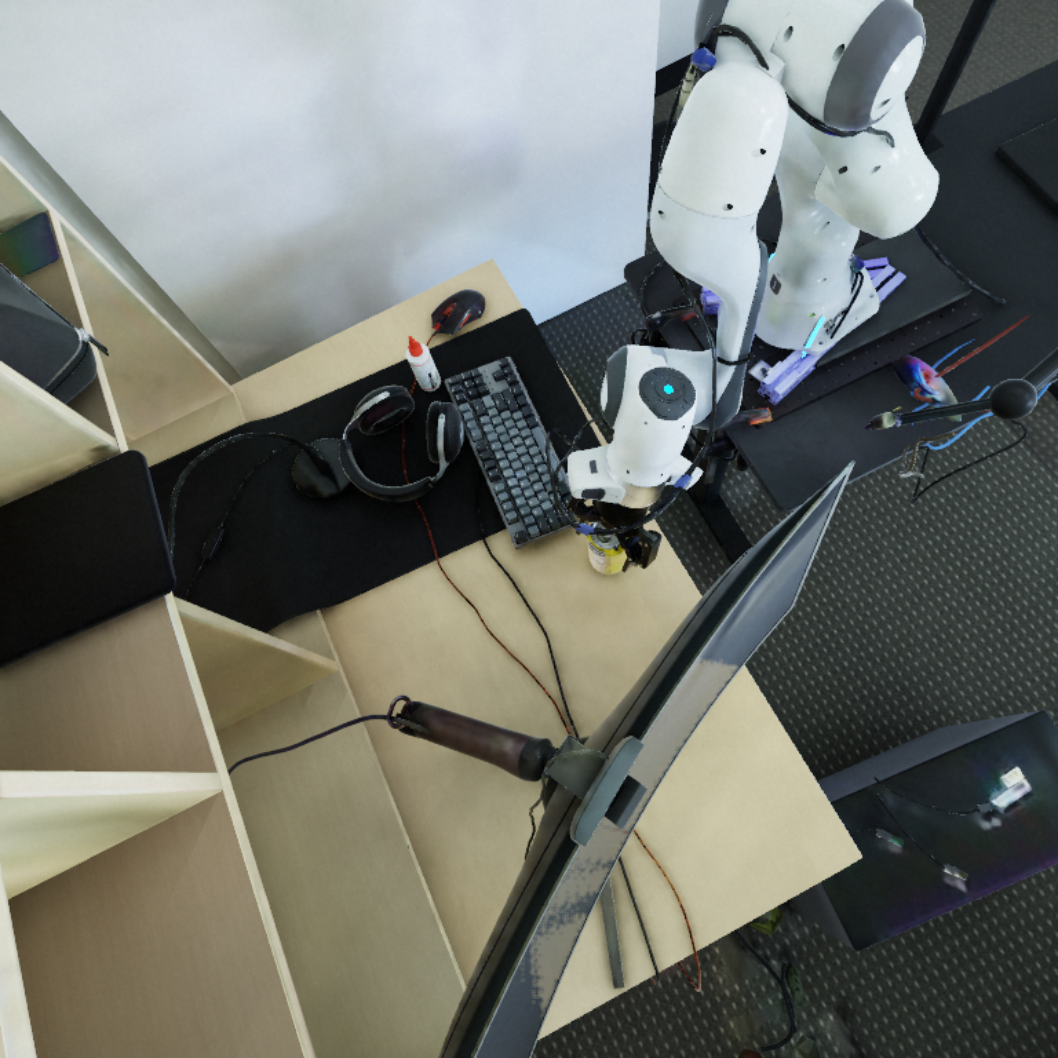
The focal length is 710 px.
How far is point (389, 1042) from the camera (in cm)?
98.8
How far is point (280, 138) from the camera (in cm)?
137.3
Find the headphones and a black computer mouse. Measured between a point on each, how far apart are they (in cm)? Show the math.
Headphones: pixel (396, 408), depth ≈ 124.7 cm
Black computer mouse: pixel (458, 317), depth ≈ 135.9 cm
Gap across the image ≈ 21.5 cm
Depth gap = 135.9 − 124.7 = 11.2 cm
Straight-line distance = √(gap across the image² + depth gap²) = √(21.5² + 11.2²) = 24.2 cm
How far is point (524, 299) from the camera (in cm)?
212.4
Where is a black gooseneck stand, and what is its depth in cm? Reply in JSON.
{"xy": [329, 470], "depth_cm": 128.5}
